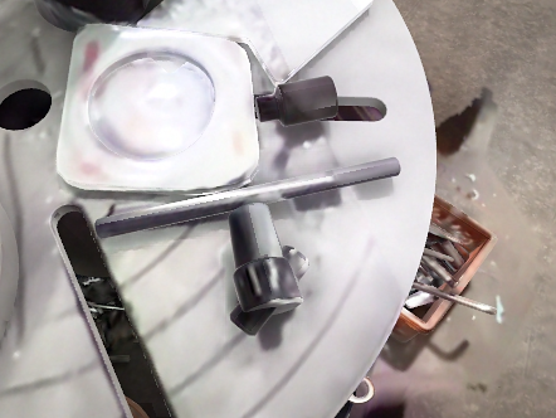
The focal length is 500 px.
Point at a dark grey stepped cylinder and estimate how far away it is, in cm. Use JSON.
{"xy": [272, 286], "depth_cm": 15.0}
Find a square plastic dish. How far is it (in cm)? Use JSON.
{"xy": [188, 120], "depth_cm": 19.7}
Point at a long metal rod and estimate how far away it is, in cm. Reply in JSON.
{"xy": [137, 224], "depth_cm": 17.1}
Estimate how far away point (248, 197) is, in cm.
17.5
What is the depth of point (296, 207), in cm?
18.4
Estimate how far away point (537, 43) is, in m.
0.800
